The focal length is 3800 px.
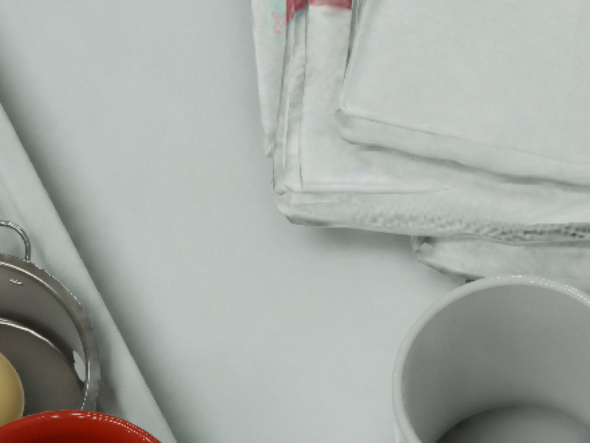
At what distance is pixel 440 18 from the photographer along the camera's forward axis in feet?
4.354

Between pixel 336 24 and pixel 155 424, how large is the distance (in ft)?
0.531

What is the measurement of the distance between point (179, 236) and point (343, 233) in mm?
60

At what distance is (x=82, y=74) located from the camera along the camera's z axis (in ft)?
4.665

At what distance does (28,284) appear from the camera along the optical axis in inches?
52.61

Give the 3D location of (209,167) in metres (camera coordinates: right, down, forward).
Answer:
(-0.032, -0.020, 1.399)

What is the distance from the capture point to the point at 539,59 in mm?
1325

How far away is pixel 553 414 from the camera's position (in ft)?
4.384

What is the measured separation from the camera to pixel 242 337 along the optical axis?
4.477 feet

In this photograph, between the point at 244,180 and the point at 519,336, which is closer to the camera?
the point at 519,336

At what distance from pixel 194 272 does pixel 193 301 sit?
1.2cm

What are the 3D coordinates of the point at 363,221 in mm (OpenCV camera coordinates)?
(24, 0, 1344)

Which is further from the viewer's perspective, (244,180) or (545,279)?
(244,180)

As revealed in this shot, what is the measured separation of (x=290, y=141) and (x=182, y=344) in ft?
0.282

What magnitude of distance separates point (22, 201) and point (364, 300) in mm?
128

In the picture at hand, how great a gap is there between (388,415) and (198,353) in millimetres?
73

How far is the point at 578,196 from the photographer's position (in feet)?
4.372

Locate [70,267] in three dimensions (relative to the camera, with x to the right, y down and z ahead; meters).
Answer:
(-0.080, 0.016, 1.347)

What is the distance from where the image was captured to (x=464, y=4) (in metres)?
1.329

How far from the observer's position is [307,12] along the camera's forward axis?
1.368 m
